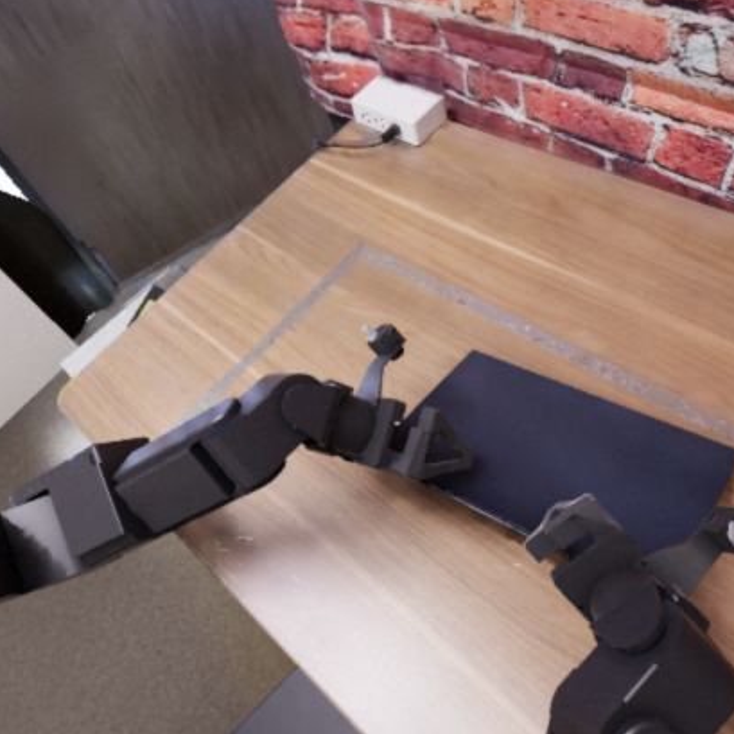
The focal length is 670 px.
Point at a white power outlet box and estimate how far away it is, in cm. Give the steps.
Pixel: (417, 113)
Edges: (355, 96), (441, 125)
Span in pixels = √((441 - 355)² + (125 - 96)²) = 91 px
Actual span ≈ 14.8 cm
Depth = focal length × actual span / span in pixels = 670 × 14.8 / 91 = 109.0 cm
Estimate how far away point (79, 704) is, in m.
1.67
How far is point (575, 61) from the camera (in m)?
0.84
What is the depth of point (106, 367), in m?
1.01
